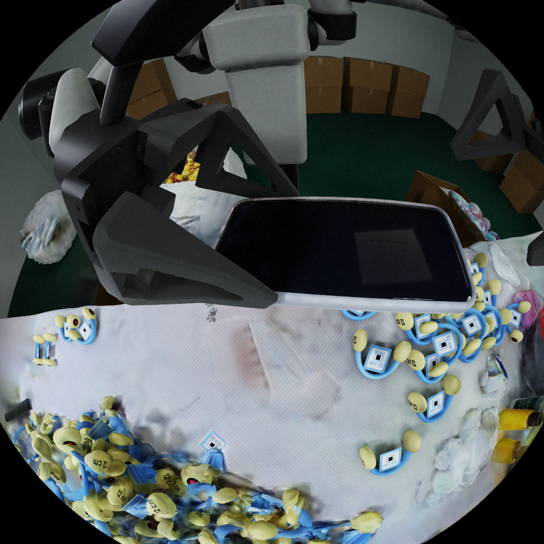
Q: quick q: the point at (457, 249) under 8.7 inches from the cam?
[A] No
[B] Yes
A: B
Q: Check if the black smartphone at (354, 233) is closer to camera than the blue yellow toy at (401, 355).
[A] No
[B] Yes
A: B
Q: If you measured from the camera, would the white crumpled scraps at (467, 415) or the point at (212, 235) be closer?
[A] the white crumpled scraps at (467, 415)
[B] the point at (212, 235)
A: A
Q: Depth-wise, which is further back, the point at (273, 367) or the point at (389, 291)?
[A] the point at (273, 367)
[B] the point at (389, 291)
A: A
Q: How far does the point at (297, 445) lie from the point of view of this shot?
[A] 25 inches
[B] 17 inches
[C] 11 inches
A: C
